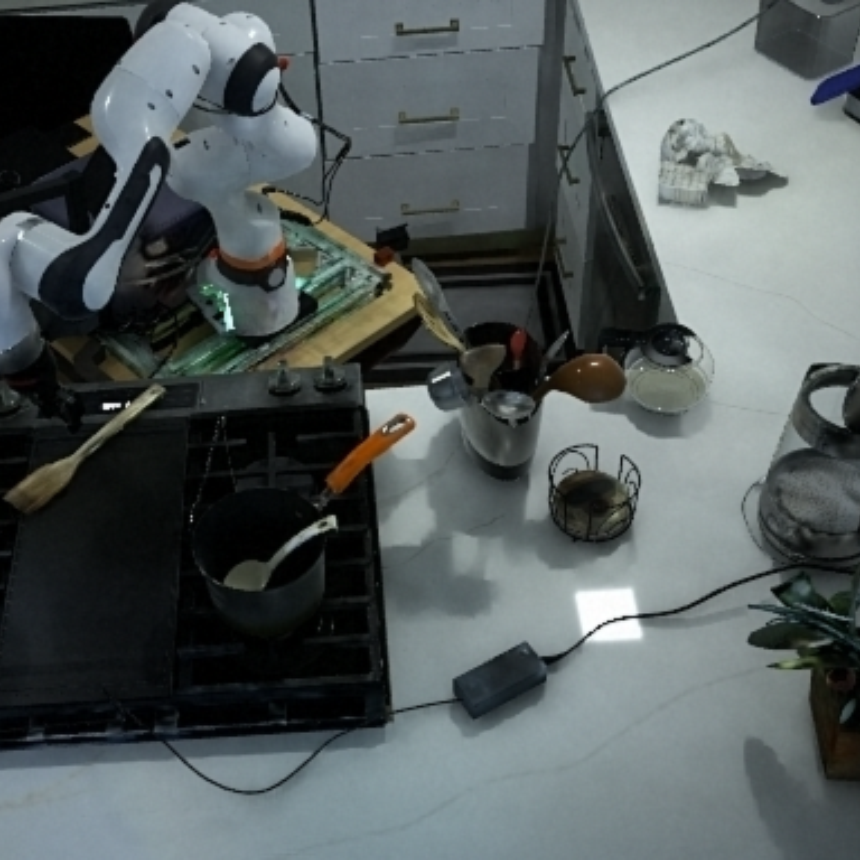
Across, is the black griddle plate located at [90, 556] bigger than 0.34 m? no
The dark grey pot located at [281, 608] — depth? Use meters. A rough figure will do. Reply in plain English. I'd say 1.7 m.
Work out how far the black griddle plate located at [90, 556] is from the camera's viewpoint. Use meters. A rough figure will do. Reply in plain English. Close to 1.8 m.
